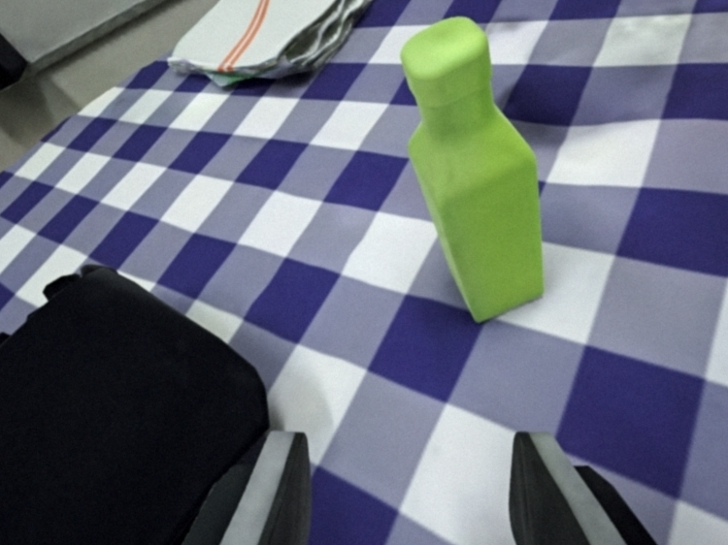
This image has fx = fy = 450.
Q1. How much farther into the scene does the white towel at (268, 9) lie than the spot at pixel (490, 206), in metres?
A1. 0.249

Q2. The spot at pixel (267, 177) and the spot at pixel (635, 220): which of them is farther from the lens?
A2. spot at pixel (267, 177)

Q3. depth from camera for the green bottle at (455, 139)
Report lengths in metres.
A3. 0.124

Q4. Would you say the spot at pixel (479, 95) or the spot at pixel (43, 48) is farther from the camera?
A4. spot at pixel (43, 48)

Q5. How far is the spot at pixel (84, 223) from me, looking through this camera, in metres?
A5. 0.358

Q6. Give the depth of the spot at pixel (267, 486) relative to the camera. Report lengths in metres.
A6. 0.069

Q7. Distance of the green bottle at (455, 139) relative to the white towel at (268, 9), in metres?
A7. 0.341

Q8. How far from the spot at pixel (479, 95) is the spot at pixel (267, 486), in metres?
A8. 0.102

